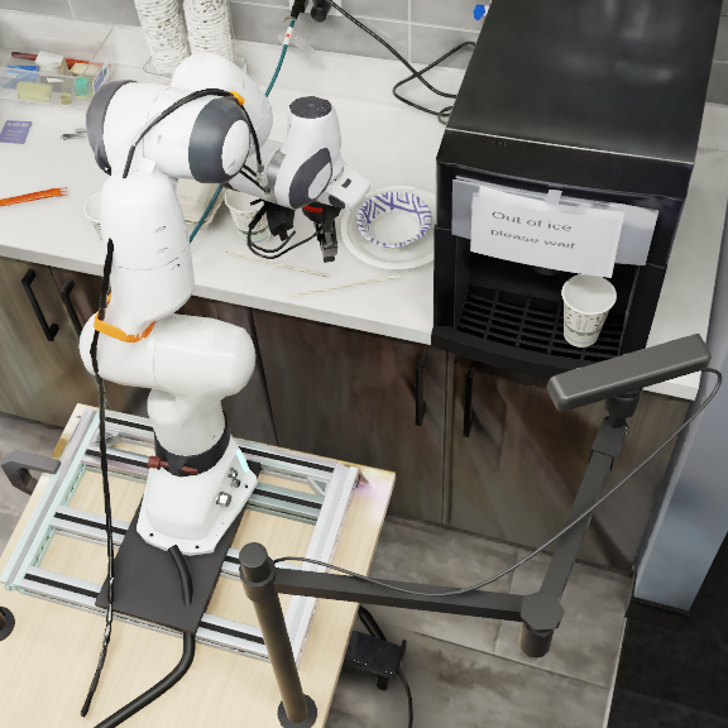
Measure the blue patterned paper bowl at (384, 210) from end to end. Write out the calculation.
Real span ≈ 14.6 cm
Opposite edges: (356, 220), (430, 220)
Span in the image = 430 − 356 = 74 px
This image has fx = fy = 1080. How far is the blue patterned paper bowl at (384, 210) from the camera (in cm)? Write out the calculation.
Depth = focal length × real span ÷ span in the image = 1080 × 14.6 ÷ 74 = 213.1 cm
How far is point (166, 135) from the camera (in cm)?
131.1
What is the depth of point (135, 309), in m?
1.41
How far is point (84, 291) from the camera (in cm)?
232.2
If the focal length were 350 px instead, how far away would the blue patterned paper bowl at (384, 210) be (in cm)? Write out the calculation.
Depth = focal length × real span ÷ span in the image = 350 × 14.6 ÷ 74 = 69.1 cm
